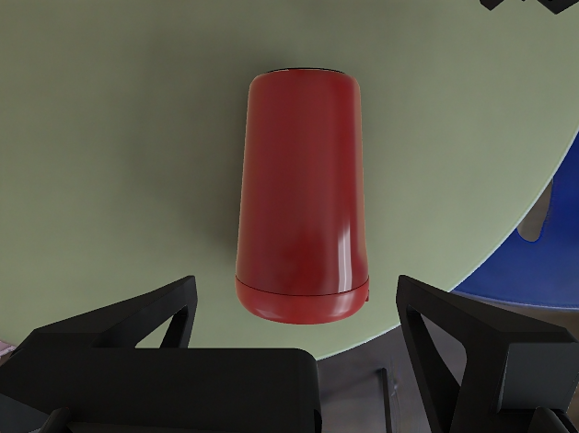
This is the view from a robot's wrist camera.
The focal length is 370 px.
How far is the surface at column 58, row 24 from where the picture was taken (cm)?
It's roughly 22.1 cm from the lens.

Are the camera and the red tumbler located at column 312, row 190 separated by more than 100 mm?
yes

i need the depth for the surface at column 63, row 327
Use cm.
9.4 cm or so.

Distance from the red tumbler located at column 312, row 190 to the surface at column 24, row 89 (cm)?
That's roughly 18.5 cm.

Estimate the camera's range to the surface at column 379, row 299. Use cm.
It's 32.0 cm away.

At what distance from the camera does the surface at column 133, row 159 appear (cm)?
25.0 cm or so.

